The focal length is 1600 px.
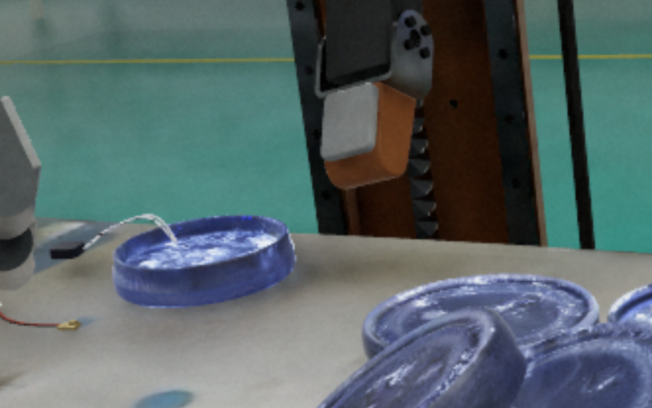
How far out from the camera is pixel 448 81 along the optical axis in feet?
3.273

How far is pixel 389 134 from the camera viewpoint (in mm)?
534

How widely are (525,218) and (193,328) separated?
0.482 m

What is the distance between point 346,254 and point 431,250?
0.031m

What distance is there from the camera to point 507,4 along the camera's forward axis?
36.93 inches

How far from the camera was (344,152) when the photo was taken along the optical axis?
1.751ft

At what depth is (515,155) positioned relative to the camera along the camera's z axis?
96.3cm

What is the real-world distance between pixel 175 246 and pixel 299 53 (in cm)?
40.6

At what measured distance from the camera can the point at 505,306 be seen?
0.438 meters

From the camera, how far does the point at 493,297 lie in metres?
0.447

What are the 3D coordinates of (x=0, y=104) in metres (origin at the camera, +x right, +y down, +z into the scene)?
(-0.078, -0.024, 0.389)

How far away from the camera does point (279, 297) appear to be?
54.1 cm

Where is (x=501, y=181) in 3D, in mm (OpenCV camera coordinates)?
(112, -14, 1010)

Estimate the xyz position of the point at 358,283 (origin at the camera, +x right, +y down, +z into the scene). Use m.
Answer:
(0.011, 0.027, 0.544)

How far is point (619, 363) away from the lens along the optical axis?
358mm
